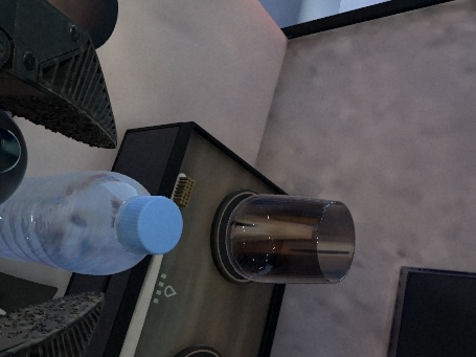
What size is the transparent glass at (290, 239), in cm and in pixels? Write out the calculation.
True size ≈ 11.4 cm
Endpoints: (226, 239), (355, 239)
Size in pixels = 355 - 226 = 129 px
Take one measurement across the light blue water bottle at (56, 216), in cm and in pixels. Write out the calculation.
True size ≈ 5.4 cm
Endpoints: (53, 267), (60, 173)
Size in pixels = √((60 - 53)² + (267 - 173)²) = 94 px
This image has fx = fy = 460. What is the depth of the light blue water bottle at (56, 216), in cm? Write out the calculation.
Depth = focal length · true size / size in pixels = 460 · 5.4 / 94 = 26.4 cm
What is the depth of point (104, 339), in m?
0.327
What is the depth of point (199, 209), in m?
0.388
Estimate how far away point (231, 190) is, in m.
0.422
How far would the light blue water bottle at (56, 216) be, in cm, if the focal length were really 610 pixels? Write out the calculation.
Depth = focal length · true size / size in pixels = 610 · 5.4 / 94 = 35.0 cm
